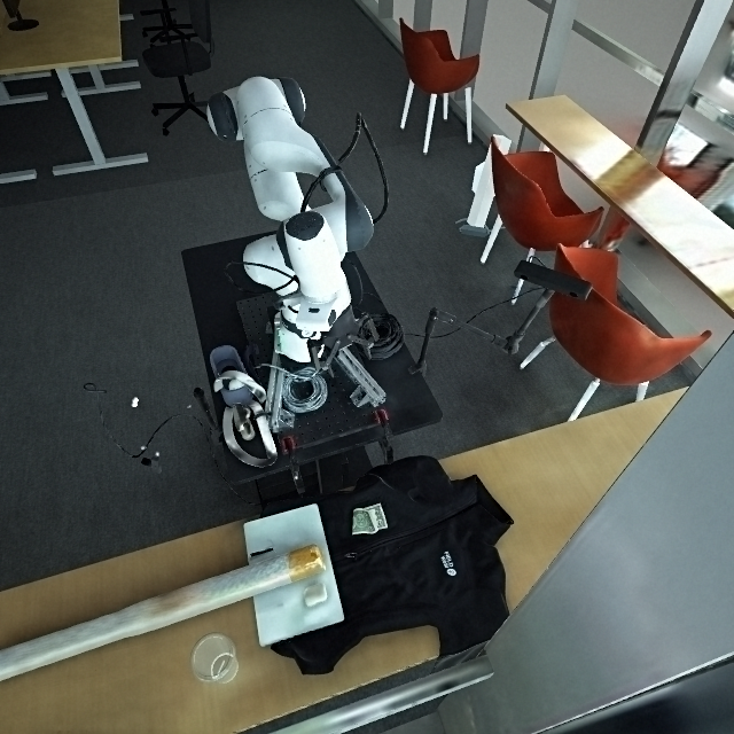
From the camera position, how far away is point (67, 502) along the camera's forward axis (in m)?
2.188

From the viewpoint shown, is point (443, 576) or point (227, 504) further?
point (227, 504)

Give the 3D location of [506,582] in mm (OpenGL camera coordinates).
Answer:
(348, -537, -1318)

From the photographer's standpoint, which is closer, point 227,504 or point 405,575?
point 405,575

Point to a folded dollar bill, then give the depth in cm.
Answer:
[368,515], 135.8 cm

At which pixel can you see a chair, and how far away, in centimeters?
(537, 219), 249.4 centimeters

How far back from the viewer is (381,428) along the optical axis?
4.753 feet

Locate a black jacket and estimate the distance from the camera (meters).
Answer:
(466, 602), 1.262 meters

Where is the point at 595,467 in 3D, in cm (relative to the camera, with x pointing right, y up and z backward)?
(66.1, -29.0, -152.3)

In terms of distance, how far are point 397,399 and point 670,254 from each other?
1.416m

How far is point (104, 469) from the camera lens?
7.501 ft

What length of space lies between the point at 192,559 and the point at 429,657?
63.2 centimetres

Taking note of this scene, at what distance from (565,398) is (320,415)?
5.029 feet

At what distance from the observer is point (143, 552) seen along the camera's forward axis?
4.463ft

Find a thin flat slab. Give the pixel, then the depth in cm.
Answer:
[284,604], 125.5 cm

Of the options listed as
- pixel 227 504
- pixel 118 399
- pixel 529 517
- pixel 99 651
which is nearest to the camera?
pixel 99 651

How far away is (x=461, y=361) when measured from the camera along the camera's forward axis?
2.684m

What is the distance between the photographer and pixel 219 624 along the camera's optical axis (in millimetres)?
1252

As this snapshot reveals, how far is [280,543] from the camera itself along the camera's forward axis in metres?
1.348

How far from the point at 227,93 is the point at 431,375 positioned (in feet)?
5.697

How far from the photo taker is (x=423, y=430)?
2.421m
